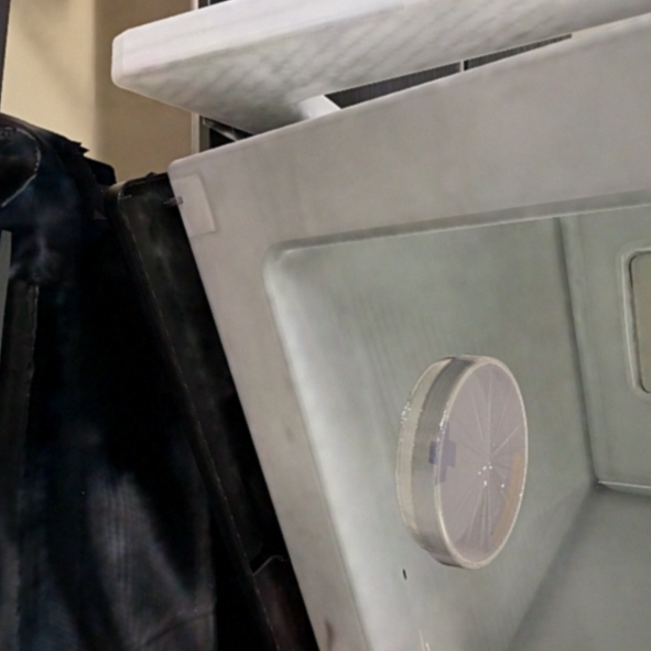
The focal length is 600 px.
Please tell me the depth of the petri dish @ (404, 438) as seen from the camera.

245 millimetres.

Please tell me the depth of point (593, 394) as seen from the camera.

425 millimetres.

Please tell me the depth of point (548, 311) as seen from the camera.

383 millimetres.

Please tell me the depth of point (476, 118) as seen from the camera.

133 millimetres.

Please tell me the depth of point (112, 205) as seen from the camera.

200 millimetres.

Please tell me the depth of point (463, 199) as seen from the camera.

142 millimetres.

